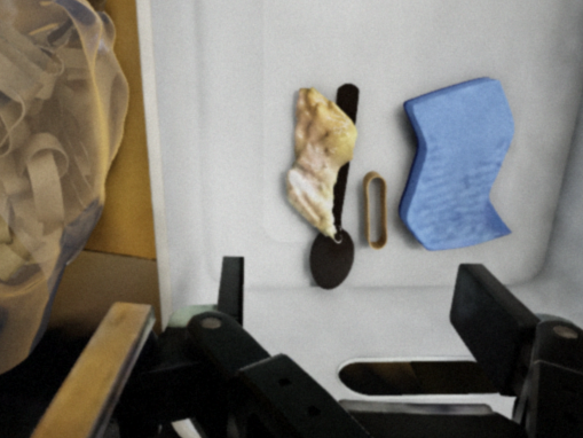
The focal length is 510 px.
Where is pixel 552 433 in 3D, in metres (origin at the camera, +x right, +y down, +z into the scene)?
(0.042, 0.035, 0.086)

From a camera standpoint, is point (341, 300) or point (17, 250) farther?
point (341, 300)

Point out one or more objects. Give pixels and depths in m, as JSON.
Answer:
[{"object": "black spoon", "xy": [335, 265], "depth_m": 0.379}, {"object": "blue sponge", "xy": [446, 154], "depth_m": 0.351}, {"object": "rubber band", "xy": [372, 174], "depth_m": 0.363}, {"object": "crumpled scrap", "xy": [314, 159], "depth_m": 0.354}]

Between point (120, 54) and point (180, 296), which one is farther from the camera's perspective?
point (120, 54)

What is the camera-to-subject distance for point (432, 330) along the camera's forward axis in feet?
1.176

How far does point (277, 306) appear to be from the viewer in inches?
14.84

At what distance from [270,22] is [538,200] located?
0.789ft

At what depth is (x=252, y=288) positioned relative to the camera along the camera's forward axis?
40.0 centimetres

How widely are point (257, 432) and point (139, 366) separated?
0.028 metres

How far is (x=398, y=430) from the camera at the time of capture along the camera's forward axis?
3.71 inches

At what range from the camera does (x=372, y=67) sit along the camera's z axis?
34.5cm

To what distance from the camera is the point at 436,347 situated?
340mm

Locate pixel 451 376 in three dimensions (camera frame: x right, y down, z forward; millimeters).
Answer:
(190, 188, 623)

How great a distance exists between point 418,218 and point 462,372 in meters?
0.314

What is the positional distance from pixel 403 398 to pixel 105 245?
9.33 inches

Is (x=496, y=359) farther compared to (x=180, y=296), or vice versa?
(x=180, y=296)

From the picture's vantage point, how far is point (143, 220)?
0.375 metres

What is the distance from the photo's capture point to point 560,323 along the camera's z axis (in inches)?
5.04
